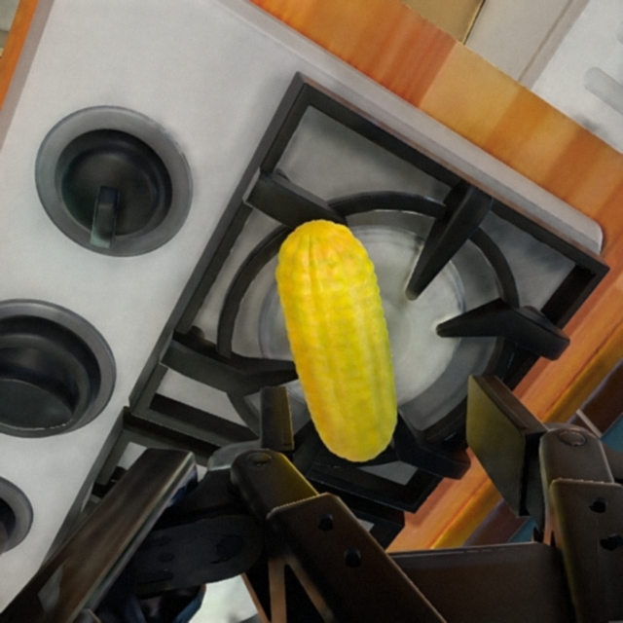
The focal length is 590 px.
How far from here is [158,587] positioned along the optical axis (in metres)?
0.111

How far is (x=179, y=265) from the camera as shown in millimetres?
211

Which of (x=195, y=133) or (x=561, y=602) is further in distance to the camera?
(x=195, y=133)

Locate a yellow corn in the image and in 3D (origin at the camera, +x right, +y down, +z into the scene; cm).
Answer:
(347, 361), at (1.1, 1.5, 17.8)

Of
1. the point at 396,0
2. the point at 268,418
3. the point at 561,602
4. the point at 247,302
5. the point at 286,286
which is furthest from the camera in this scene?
the point at 247,302

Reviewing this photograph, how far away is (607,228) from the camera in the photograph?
0.801ft

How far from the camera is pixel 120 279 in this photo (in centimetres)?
21.0

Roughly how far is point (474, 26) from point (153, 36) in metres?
0.174

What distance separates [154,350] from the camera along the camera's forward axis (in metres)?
0.221

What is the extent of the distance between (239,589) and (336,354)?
161mm

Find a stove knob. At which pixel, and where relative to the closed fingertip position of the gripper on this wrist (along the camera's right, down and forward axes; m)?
(127, 191), offset (-0.075, -0.065, 0.010)

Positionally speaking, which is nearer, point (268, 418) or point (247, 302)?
point (268, 418)

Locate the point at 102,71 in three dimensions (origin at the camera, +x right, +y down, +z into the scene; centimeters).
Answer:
(-6.4, -7.3, 18.0)

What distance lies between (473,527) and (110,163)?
25.7 cm

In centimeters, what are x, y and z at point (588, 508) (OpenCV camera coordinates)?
(4.4, 3.2, 9.4)

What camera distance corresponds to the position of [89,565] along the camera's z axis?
3.33 inches

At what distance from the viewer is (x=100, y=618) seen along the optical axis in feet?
0.314

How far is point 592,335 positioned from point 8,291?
24.2 cm

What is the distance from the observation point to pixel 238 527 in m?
0.113
